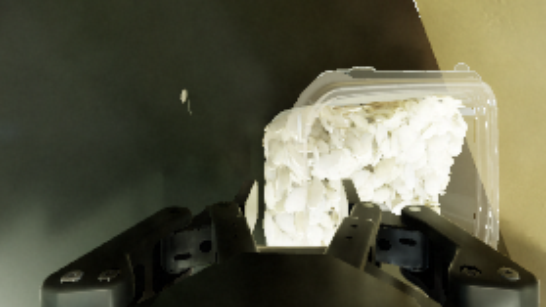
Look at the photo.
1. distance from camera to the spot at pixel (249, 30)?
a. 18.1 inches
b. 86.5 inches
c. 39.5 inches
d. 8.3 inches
d.
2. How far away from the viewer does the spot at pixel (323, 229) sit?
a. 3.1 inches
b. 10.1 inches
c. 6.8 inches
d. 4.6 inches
b.
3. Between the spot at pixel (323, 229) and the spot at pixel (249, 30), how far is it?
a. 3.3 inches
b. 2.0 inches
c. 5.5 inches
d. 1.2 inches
c.
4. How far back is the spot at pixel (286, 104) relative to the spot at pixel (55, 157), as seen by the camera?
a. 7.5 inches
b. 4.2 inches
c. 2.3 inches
c.
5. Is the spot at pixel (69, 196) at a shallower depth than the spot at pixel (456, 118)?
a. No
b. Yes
b.
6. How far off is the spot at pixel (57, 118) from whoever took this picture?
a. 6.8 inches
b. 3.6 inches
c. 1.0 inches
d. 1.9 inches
a.
